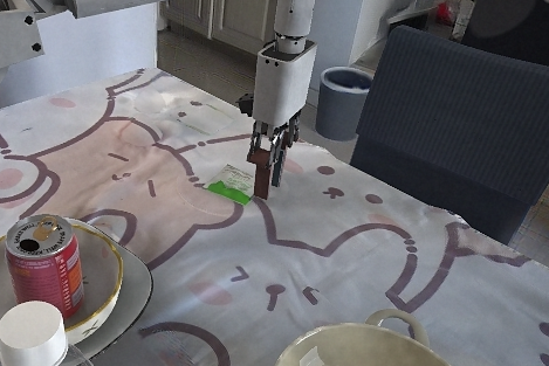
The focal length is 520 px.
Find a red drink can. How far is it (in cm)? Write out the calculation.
Position in the image: (47, 237)
Opposite edges: (8, 272), (80, 263)
Span in pixels = sqrt((80 - 8)^2 + (272 - 263)^2) = 73 px
Real span ≈ 6.3 cm
Distance = focal length * real span / span in pixels = 520 * 6.3 / 73 = 44.9 cm
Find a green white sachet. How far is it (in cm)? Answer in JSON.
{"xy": [224, 185], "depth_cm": 72.7}
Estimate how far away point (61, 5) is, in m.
0.43
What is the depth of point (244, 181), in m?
0.73
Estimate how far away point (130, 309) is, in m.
0.51
